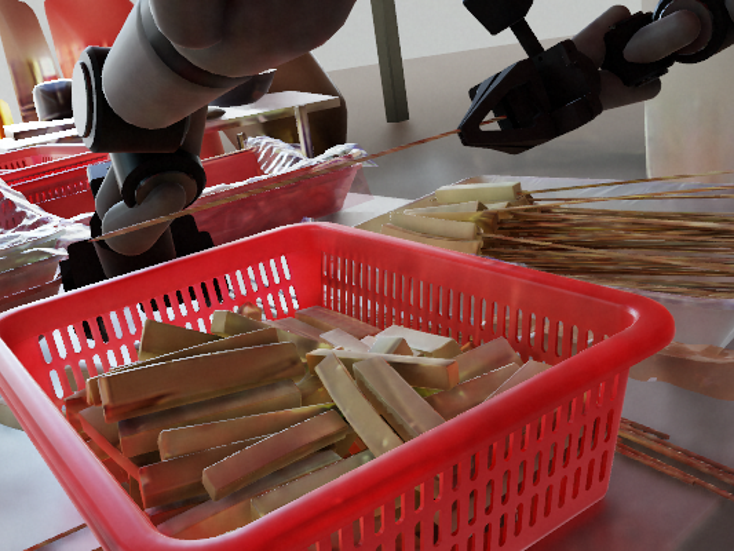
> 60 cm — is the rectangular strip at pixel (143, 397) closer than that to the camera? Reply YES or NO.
YES
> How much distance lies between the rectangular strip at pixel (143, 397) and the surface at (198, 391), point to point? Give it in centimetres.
2.6
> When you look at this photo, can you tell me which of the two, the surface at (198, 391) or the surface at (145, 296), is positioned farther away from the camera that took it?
surface at (145, 296)
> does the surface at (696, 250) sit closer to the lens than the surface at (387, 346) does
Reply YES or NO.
NO
